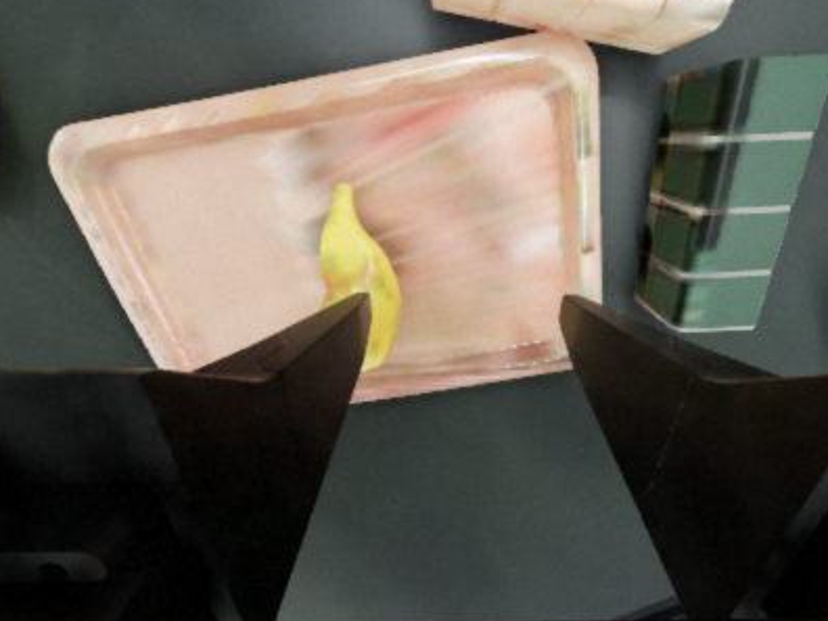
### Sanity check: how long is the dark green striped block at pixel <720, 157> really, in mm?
about 96 millimeters

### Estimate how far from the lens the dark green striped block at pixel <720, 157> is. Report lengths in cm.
about 11.6 centimeters

